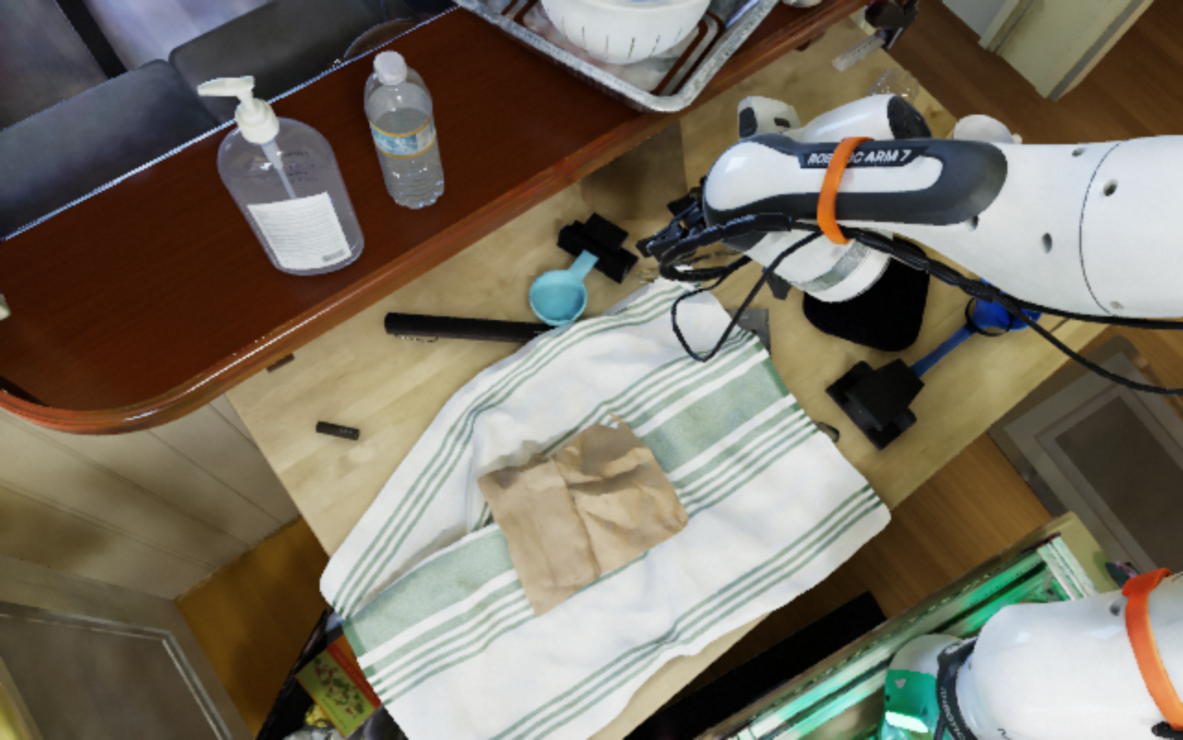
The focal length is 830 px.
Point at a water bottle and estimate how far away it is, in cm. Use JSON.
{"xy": [402, 139], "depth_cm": 80.2}
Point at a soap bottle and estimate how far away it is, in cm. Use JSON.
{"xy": [320, 217], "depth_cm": 78.5}
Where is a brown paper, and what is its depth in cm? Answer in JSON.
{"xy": [568, 542], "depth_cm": 92.5}
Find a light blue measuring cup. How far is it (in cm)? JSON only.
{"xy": [568, 289], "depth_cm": 106.5}
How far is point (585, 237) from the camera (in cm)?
104.9
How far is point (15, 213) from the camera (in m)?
1.560
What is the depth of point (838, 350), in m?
1.072
